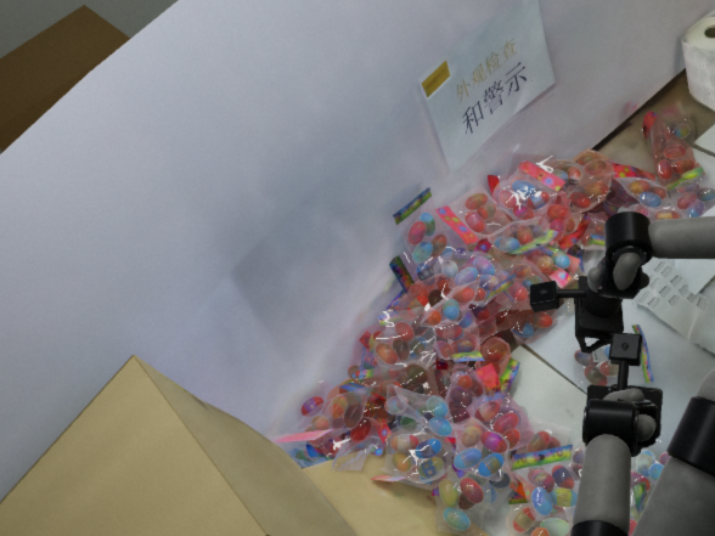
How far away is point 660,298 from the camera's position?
4.813ft

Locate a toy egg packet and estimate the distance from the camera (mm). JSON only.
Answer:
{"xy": [547, 480], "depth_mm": 1270}

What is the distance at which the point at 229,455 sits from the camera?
1.016m

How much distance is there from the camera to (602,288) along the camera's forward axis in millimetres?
1171

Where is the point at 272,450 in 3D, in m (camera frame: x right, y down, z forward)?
(-0.121, 0.262, 1.219)

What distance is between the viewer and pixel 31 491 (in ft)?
3.224

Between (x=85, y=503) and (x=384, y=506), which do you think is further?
(x=384, y=506)

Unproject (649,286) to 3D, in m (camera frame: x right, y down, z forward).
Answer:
(0.522, 0.032, 1.486)

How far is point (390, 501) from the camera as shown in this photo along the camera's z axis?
4.325 ft

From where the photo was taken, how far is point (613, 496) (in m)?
0.920

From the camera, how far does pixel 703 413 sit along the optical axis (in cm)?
75.7

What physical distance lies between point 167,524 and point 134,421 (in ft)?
0.507

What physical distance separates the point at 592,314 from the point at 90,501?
0.749 metres

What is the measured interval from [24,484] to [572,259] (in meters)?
0.983

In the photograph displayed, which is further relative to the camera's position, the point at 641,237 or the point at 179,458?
the point at 641,237

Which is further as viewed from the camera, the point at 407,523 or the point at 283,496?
the point at 407,523

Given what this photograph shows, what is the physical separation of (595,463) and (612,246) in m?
0.318

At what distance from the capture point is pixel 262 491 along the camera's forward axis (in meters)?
0.988
